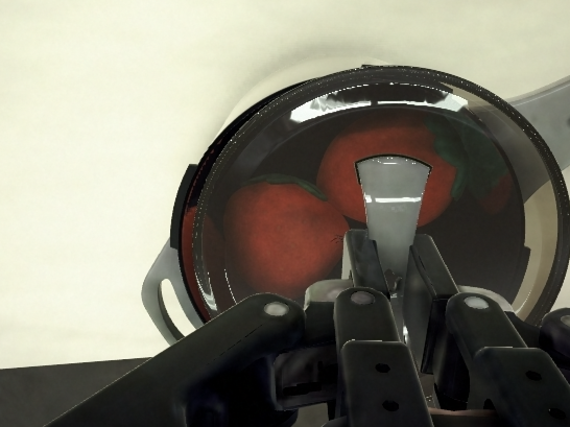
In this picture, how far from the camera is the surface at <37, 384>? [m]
1.222
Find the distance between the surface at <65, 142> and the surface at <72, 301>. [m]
0.080
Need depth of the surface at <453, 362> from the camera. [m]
0.129
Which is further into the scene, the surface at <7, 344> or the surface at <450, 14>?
surface at <7, 344>
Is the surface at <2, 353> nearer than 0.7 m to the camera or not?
Yep.
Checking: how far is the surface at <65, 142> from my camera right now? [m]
0.266
